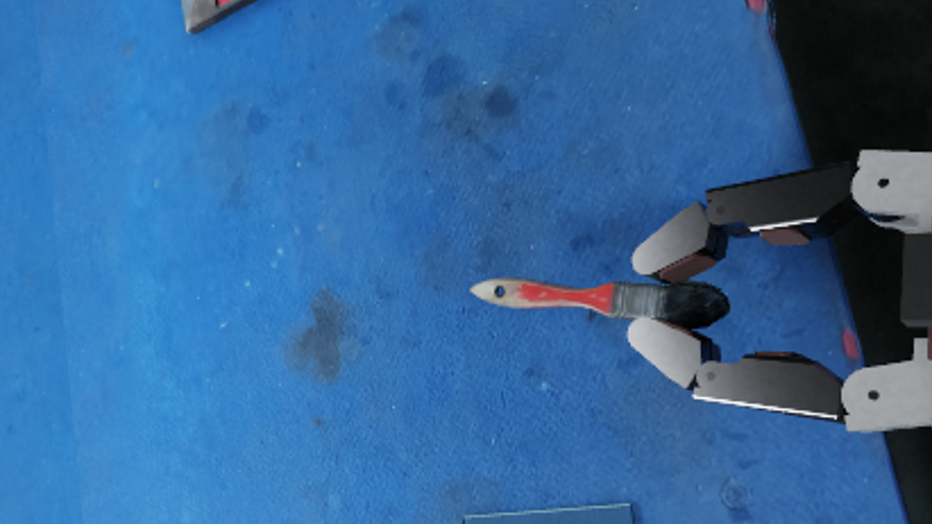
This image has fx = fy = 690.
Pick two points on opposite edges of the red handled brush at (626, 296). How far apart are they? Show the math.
Real span ≈ 17.1 cm
Endpoints: (488, 280), (729, 308)
Span in the image = √((729 − 488)² + (308 − 280)²) = 243 px
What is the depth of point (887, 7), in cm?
116.9
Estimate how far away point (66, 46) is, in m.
0.81
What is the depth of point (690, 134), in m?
0.53
